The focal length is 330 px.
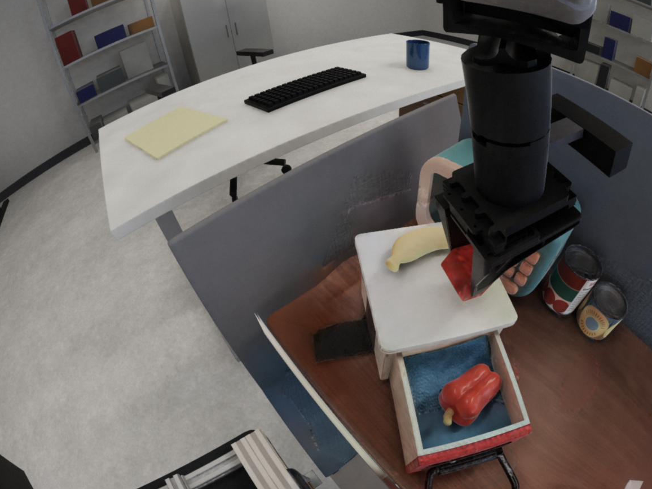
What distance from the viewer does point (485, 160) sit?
19.7 centimetres

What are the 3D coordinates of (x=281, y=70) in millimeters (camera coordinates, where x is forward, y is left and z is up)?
(1072, 161, 630)

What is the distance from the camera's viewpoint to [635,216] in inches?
11.47

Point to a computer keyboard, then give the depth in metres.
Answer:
(268, 104), 0.779 metres

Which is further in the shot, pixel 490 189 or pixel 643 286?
pixel 643 286

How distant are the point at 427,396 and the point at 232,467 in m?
0.232

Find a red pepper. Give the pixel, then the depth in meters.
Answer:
(455, 403), 0.264 meters

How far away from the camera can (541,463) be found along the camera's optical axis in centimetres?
25.6

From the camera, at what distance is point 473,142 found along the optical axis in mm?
203

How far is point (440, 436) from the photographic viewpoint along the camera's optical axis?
0.884 ft

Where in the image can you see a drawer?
(490, 446)

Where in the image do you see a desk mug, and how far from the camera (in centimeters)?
[414,61], 94.4 centimeters

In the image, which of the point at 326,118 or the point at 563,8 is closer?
the point at 563,8

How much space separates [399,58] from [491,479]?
4.163 ft

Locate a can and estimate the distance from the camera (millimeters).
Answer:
(602,309), 324 millimeters

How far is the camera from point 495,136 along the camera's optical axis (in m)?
0.175

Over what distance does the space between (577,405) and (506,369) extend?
0.532 ft

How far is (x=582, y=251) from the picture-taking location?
14.38 inches

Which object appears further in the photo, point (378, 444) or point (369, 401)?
point (369, 401)

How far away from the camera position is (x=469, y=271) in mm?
273

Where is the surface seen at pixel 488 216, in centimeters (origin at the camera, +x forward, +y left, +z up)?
(21.4, -11.6, 2.0)

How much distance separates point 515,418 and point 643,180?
322mm
